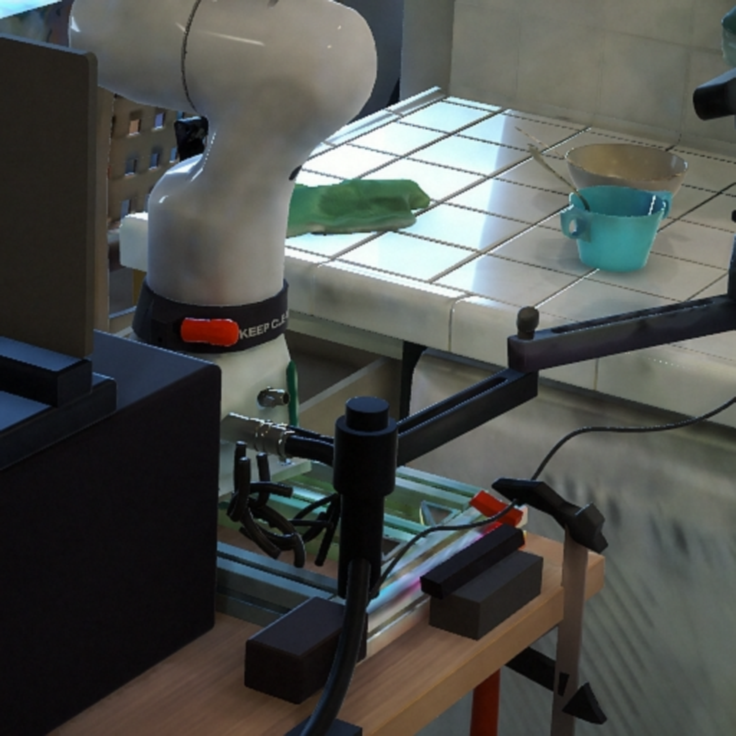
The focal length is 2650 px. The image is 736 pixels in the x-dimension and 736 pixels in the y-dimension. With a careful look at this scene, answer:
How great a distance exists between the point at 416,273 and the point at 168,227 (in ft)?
1.982

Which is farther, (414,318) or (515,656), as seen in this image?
(414,318)

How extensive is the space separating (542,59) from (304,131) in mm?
1182

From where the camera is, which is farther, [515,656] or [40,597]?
[515,656]

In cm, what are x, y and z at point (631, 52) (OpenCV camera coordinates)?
(30.6, -36.6, 307.6)

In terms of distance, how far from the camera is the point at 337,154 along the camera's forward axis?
9.768ft

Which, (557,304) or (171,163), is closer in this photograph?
(557,304)

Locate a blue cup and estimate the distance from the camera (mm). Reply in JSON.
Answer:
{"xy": [630, 230], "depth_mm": 2630}

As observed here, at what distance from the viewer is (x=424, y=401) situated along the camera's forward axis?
8.512 feet

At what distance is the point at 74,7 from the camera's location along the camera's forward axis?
6.758ft

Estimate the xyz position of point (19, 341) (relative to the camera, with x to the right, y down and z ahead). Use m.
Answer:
(-0.234, -0.018, 1.781)

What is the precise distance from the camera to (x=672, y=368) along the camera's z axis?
8.017 feet

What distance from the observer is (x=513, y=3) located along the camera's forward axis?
3.137 m

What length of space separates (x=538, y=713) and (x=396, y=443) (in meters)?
0.793

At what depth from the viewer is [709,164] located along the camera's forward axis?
300.7cm

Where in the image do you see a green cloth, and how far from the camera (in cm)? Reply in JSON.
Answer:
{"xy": [339, 201], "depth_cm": 276.7}

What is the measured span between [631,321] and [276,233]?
293 millimetres

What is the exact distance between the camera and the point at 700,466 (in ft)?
8.065

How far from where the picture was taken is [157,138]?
159.11 inches
